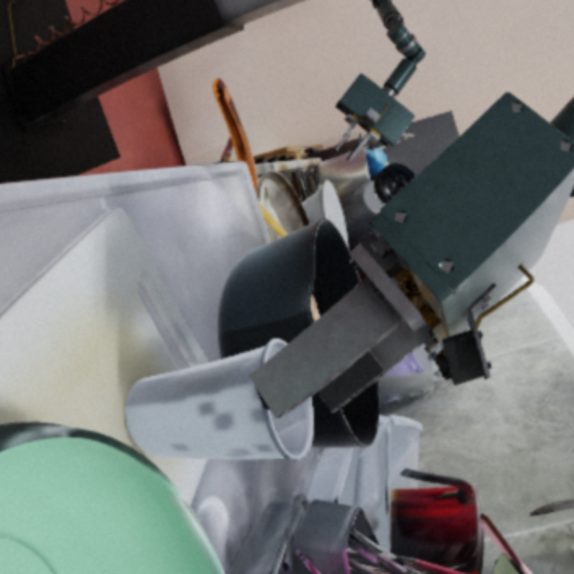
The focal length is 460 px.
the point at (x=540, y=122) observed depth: 16cm
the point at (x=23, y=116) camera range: 89cm
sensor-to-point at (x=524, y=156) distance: 16cm
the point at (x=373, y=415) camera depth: 46cm
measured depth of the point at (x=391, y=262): 18cm
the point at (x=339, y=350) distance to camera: 20cm
